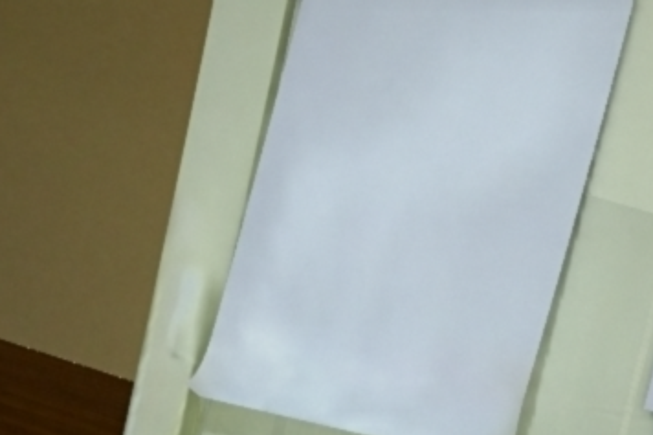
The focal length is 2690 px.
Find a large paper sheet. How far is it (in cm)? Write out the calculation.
Pixel: (336, 316)
Endpoints: (260, 158), (570, 238)
Span in the image = sqrt((570 - 260)^2 + (238 - 158)^2) = 320 px
Physical span ≈ 37.5 cm
Depth = focal length * physical span / span in the image = 2690 * 37.5 / 320 = 315.2 cm
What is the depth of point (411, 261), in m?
3.080
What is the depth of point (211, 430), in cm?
325.4
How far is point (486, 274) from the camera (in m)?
3.061
